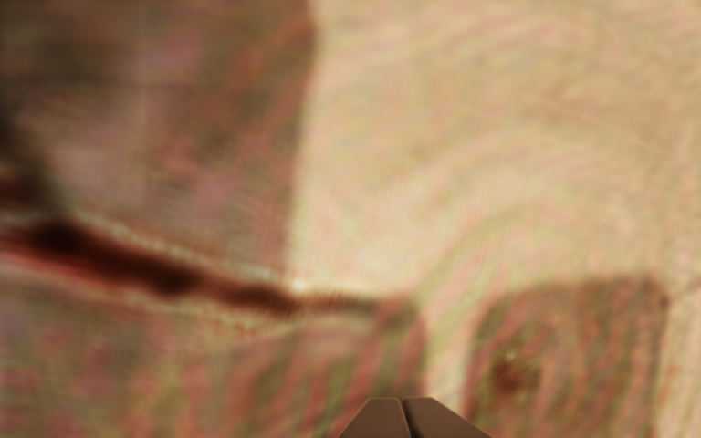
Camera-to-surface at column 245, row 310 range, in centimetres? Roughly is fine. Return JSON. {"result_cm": 11}
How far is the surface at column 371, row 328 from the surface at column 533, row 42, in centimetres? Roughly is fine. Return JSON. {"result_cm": 5}
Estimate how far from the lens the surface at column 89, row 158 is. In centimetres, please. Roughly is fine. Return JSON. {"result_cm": 9}
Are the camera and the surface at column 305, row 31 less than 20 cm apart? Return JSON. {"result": true}
